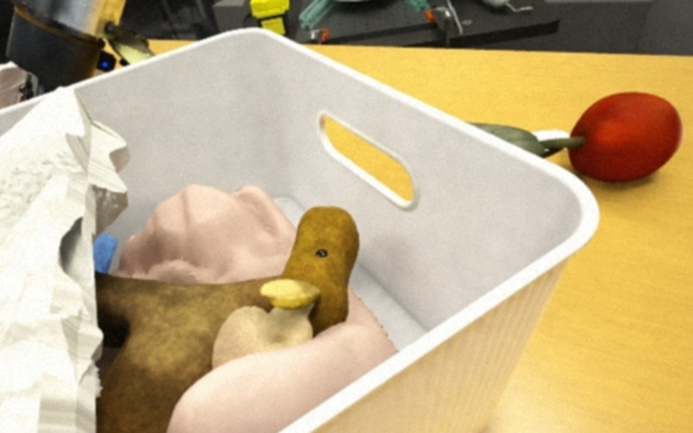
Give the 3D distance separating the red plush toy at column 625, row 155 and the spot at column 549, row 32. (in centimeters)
53.3 cm.
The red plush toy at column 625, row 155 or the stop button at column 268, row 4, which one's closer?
The red plush toy.
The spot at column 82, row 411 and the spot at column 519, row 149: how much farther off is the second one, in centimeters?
7.7 cm.
